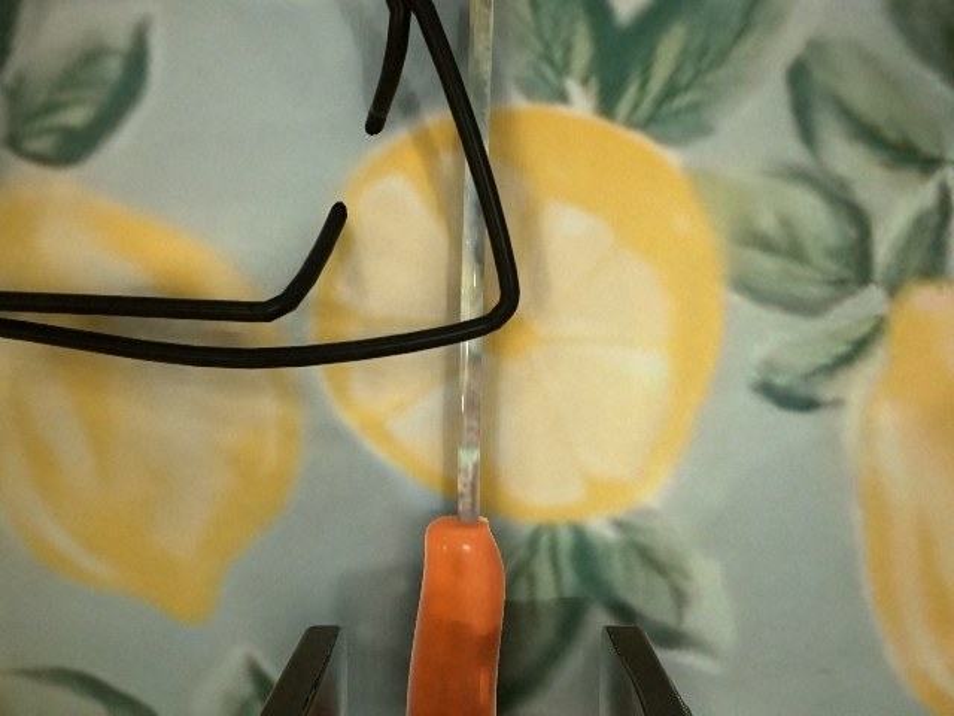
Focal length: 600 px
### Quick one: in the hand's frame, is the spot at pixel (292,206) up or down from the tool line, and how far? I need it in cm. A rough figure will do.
8 centimeters up

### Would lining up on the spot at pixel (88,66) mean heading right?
Nope

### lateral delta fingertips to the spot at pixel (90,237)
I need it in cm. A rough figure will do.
7 centimeters left

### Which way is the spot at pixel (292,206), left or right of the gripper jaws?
Left

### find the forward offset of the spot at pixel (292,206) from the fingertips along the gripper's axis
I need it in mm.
7 millimeters

